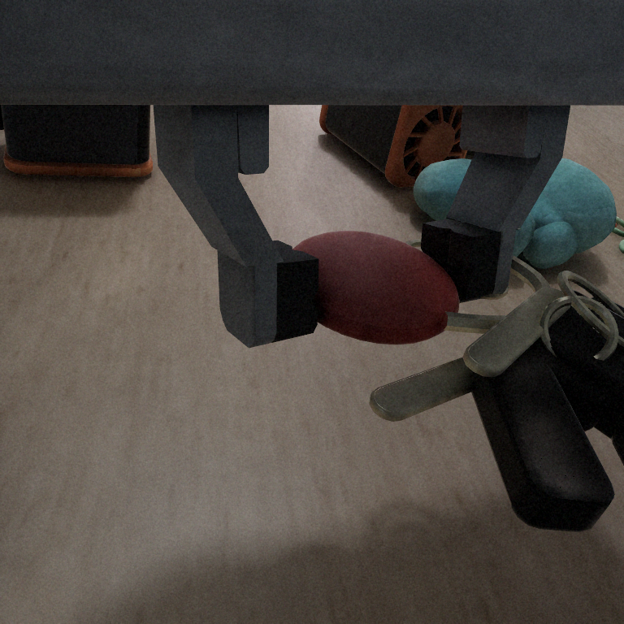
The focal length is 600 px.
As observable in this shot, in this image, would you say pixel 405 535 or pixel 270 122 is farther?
pixel 270 122

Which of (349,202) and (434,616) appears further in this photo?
(349,202)

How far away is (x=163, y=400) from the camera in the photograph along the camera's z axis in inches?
7.79

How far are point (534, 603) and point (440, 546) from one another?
2.8cm

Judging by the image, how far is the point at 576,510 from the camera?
9.6 centimetres

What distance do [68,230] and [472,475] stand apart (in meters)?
0.200

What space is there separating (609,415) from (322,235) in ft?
0.242

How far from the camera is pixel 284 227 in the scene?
12.14 inches

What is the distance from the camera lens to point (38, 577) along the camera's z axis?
0.145 metres

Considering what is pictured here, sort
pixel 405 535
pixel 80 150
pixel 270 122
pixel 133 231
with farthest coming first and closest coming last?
pixel 270 122, pixel 80 150, pixel 133 231, pixel 405 535

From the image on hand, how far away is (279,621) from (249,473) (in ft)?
0.147

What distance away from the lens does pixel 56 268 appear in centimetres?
24.6

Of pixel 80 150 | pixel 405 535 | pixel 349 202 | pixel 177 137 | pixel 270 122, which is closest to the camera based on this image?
pixel 177 137

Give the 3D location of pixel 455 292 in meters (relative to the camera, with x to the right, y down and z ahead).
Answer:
(0.033, -0.004, 0.138)

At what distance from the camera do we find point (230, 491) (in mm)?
174

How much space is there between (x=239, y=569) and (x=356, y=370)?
0.092 metres

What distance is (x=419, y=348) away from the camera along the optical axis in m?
0.246

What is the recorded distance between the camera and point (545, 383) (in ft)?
0.381

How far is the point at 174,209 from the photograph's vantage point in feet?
0.996

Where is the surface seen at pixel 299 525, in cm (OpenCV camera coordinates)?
(-0.4, 6.0, 16.9)

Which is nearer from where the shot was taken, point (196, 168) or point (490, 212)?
point (196, 168)

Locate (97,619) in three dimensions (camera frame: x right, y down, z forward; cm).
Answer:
(-5.0, 7.2, 14.0)

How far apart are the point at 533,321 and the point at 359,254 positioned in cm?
4.0
